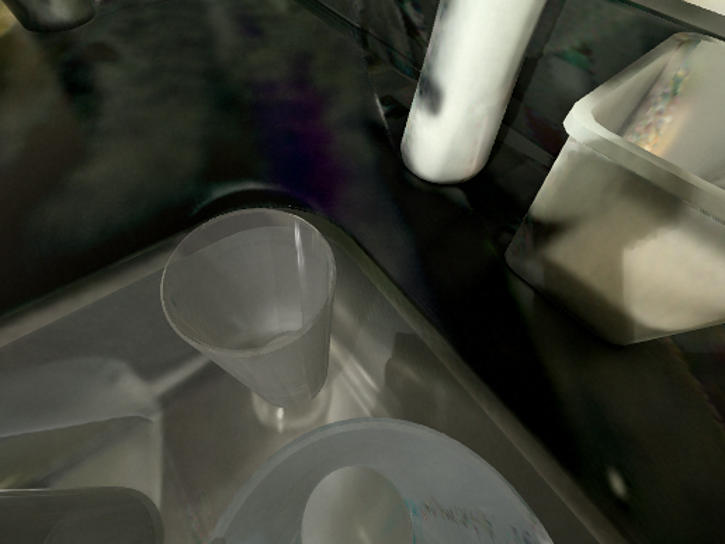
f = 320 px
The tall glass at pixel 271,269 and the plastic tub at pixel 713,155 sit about 20.9 cm from each other.
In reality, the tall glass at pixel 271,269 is 8.6 cm wide.
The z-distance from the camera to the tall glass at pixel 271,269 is 19.4 cm.
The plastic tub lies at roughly 13.1 cm from the camera.
